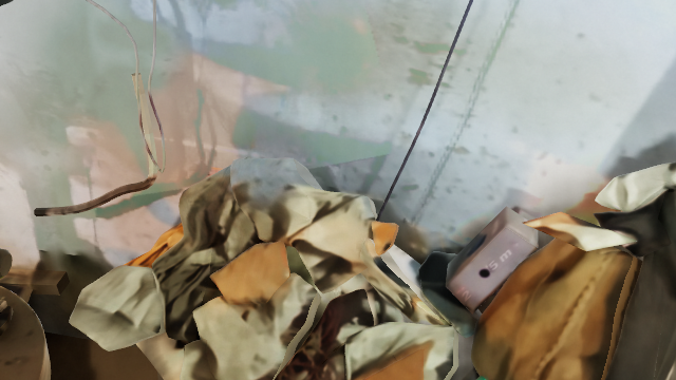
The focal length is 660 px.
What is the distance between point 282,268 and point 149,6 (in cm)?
51.6

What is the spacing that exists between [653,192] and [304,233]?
56.8cm

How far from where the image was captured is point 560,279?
41.08 inches

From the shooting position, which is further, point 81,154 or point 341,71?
point 81,154

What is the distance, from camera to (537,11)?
106.6 cm

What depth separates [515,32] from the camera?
108.8cm

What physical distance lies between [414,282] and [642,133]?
480 mm

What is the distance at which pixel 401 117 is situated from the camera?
1.19 m

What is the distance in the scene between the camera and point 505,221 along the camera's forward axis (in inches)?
45.97

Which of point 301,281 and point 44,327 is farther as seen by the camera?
point 44,327

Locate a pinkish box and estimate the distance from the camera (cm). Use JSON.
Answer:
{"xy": [506, 245], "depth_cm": 115.1}

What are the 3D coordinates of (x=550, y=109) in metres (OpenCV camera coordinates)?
(0.371, -0.141, 1.142)

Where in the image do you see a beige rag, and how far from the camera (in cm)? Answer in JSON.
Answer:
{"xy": [284, 189], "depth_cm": 110.6}

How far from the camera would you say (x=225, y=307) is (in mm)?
1057

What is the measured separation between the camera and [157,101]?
124.4 cm

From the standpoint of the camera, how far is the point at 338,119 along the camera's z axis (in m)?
1.21

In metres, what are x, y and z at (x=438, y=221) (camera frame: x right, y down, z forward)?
(0.198, 0.061, 1.287)

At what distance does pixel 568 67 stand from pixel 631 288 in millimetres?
376

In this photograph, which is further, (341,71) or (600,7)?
(341,71)
